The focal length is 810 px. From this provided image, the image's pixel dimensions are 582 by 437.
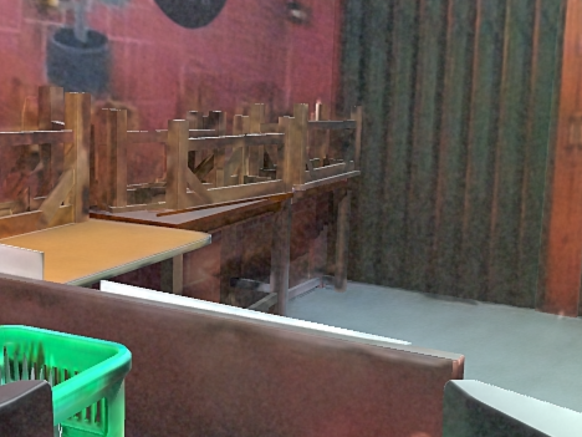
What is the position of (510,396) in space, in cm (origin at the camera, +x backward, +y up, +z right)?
(-9.6, -2.1, 2.6)

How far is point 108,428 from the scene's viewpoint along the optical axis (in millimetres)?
423

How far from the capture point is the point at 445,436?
10.8cm

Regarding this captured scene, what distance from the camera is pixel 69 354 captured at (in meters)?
0.45

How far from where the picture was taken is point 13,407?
0.09 metres

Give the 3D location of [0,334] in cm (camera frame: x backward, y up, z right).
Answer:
(-46.7, -6.7, -16.9)

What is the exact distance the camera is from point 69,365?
17.91 inches

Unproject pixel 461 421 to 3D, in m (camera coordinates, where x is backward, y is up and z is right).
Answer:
(-0.098, -0.025, 0.021)

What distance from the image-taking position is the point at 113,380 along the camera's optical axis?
1.361 ft

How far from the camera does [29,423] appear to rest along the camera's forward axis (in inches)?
3.89

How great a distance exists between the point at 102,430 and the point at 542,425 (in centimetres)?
40.5

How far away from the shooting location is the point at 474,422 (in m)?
0.09

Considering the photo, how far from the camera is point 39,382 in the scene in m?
0.10
